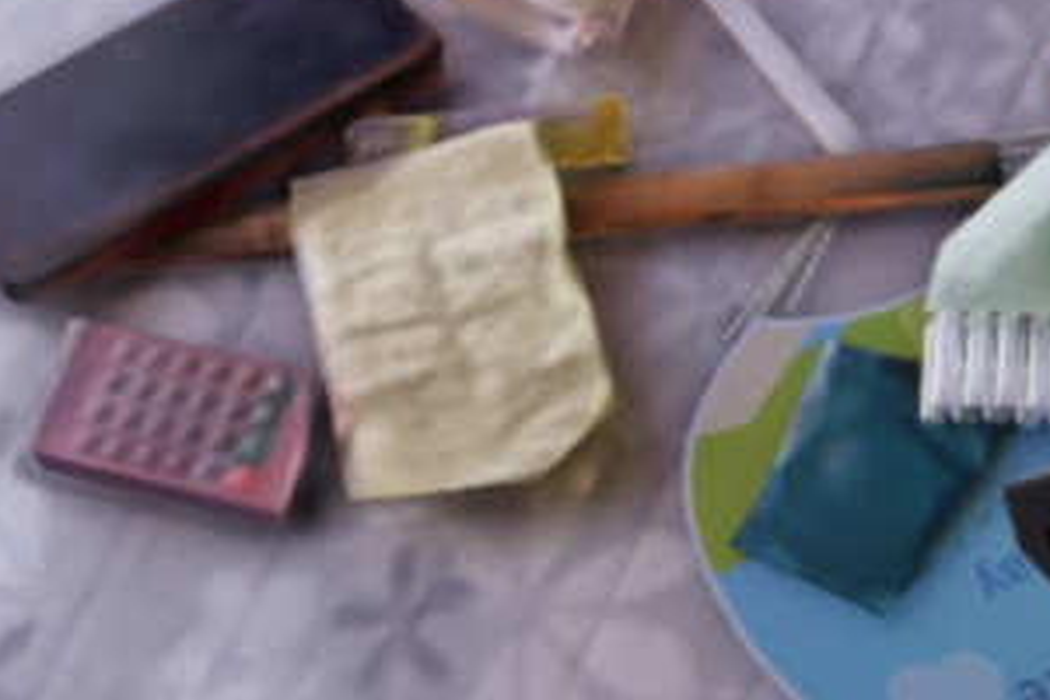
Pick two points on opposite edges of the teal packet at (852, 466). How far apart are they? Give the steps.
True span ≈ 5.7 cm
Edge pixels: (787, 435), (972, 524)
Span in the image = √((972 − 787)² + (524 − 435)²) = 205 px
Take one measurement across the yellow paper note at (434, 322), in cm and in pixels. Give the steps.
True span ≈ 8.0 cm
Edge pixels: (318, 354), (584, 283)
Span in the image = √((584 − 318)² + (354 − 283)²) = 275 px
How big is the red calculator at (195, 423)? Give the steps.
True span ≈ 8.3 cm
Edge pixels: (49, 387), (307, 451)
Span in the image = √((307 − 49)² + (451 − 387)²) = 266 px
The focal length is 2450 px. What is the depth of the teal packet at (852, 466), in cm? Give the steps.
Depth = focal length × true span ÷ span in the image = 2450 × 5.7 ÷ 205 = 68.1 cm
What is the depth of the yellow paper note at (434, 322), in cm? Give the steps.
Depth = focal length × true span ÷ span in the image = 2450 × 8.0 ÷ 275 = 71.3 cm
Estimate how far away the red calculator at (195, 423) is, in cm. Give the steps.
Depth = focal length × true span ÷ span in the image = 2450 × 8.3 ÷ 266 = 76.4 cm
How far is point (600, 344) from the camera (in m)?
0.706
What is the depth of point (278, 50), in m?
0.788
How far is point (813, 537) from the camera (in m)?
0.679
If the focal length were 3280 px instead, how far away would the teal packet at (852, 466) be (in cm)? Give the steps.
Depth = focal length × true span ÷ span in the image = 3280 × 5.7 ÷ 205 = 91.2 cm
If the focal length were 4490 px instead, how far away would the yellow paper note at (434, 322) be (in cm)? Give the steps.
Depth = focal length × true span ÷ span in the image = 4490 × 8.0 ÷ 275 = 130.6 cm
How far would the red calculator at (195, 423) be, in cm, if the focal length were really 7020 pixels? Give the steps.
Depth = focal length × true span ÷ span in the image = 7020 × 8.3 ÷ 266 = 219.0 cm
